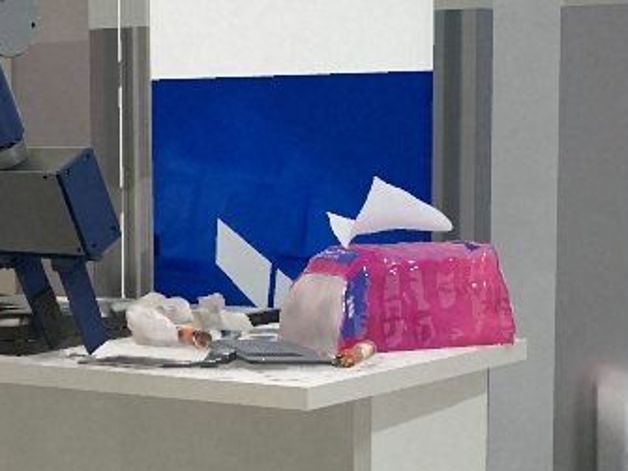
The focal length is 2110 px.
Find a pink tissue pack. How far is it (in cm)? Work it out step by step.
Location: (325, 319)
Opposite edges: (306, 269), (498, 257)
Span in pixels = sqrt((498 - 306)^2 + (269 - 257)^2) = 192 px
Physical span: about 17.1 cm
Distance from the camera = focal length * physical span / span in pixels = 2110 * 17.1 / 192 = 187.9 cm
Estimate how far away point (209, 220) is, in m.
2.20
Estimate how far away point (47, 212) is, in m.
1.75
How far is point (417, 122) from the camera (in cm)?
201.7
